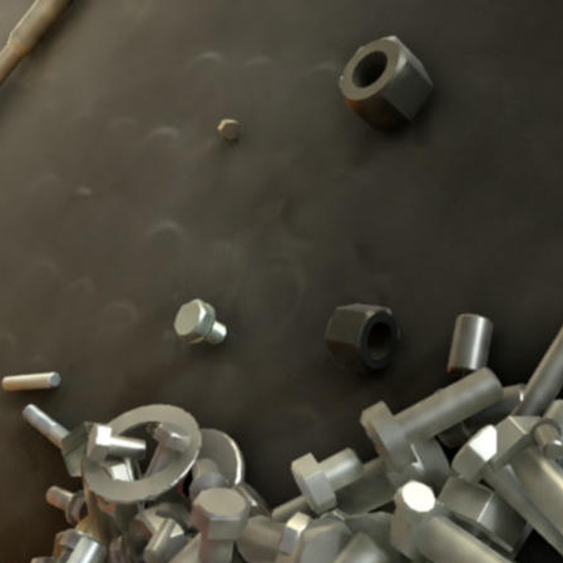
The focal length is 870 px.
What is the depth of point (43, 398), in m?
0.274
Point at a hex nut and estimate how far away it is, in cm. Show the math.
Position in the image: (364, 350)
Endpoints: (326, 332), (397, 342)
Span in pixels = sqrt((397 - 326)^2 + (342 - 332)^2) = 72 px
Real span ≈ 1.6 cm
Distance from the camera = focal length * real span / span in pixels = 870 * 1.6 / 72 = 19.3 cm
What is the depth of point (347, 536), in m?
0.149
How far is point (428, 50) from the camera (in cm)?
21.5
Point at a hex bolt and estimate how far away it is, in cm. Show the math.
Position in the image: (193, 316)
Endpoints: (179, 338), (215, 314)
Span in pixels = sqrt((215 - 179)^2 + (338 - 314)^2) = 43 px
Real span ≈ 1.1 cm
Distance from the camera = focal length * real span / span in pixels = 870 * 1.1 / 43 = 22.3 cm
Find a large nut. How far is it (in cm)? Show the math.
Position in the image: (376, 77)
Endpoints: (354, 54), (415, 115)
Span in pixels = sqrt((415 - 354)^2 + (115 - 54)^2) = 86 px
Real span ≈ 2.1 cm
Distance from the camera = focal length * real span / span in pixels = 870 * 2.1 / 86 = 21.2 cm
